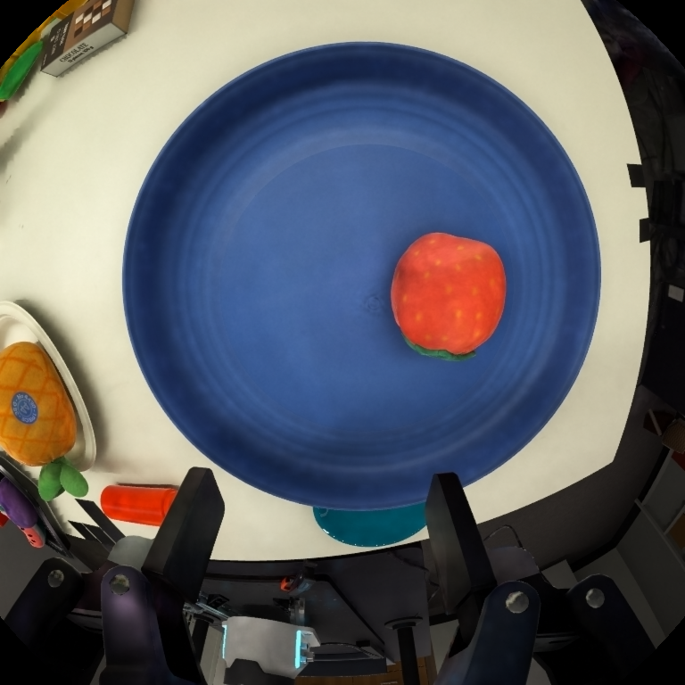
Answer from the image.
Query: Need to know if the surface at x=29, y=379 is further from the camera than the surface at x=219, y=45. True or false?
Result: True.
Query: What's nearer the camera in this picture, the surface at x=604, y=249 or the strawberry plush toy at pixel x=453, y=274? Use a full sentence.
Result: Of the strawberry plush toy at pixel x=453, y=274 and the surface at x=604, y=249, the one nearer the lens is the strawberry plush toy at pixel x=453, y=274.
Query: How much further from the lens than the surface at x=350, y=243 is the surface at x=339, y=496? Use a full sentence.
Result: From the camera, the surface at x=339, y=496 is more distant than the surface at x=350, y=243 by 3.1 cm.
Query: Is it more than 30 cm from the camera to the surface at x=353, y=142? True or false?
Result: False.
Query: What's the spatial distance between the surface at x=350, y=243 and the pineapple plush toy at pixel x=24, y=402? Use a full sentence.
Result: The estimated distance from the pineapple plush toy at pixel x=24, y=402 to the surface at x=350, y=243 is 23.8 cm.
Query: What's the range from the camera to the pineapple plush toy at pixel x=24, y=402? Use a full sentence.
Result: The distance from the camera to the pineapple plush toy at pixel x=24, y=402 is 11.9 cm.
